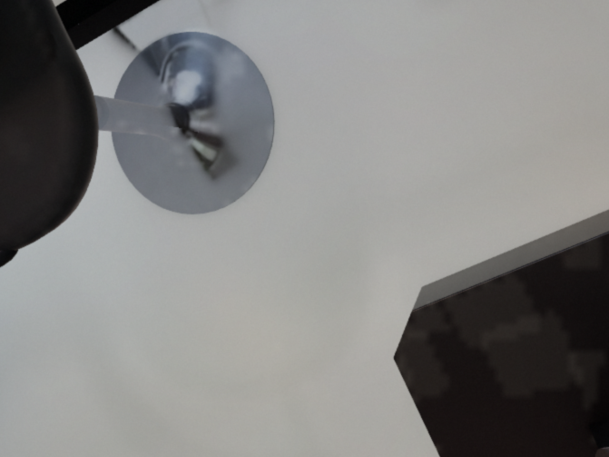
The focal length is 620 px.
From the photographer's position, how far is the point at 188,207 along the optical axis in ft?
4.387

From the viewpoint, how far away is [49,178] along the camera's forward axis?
2.161ft

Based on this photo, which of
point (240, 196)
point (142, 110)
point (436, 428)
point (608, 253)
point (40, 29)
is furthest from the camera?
point (240, 196)

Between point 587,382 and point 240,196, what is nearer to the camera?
point 587,382

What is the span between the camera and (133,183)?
4.487ft

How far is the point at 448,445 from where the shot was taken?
3.353ft

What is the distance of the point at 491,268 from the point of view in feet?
3.510

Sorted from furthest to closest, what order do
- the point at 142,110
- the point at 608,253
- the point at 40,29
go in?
the point at 142,110
the point at 608,253
the point at 40,29

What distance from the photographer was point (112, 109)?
3.262 ft

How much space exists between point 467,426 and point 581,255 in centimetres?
32.1

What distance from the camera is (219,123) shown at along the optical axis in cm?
127.5

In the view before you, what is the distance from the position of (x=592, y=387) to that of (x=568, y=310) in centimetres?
12.4

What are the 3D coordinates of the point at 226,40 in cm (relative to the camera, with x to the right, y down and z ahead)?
(-16.1, -38.1, 128.9)

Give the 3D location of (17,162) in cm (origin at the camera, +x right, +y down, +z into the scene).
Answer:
(-31.3, -7.2, 66.7)

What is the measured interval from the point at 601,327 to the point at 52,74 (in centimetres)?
82.5

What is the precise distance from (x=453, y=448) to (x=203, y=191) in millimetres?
701

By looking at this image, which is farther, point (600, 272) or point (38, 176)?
point (600, 272)

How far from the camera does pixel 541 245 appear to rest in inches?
42.09

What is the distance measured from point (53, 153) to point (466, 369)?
701 mm

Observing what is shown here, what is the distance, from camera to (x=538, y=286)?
96.5cm

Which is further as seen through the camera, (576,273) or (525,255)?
(525,255)

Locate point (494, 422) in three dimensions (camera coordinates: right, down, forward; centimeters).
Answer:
(30.2, 31.0, 100.0)

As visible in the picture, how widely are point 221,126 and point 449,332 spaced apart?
2.006 feet
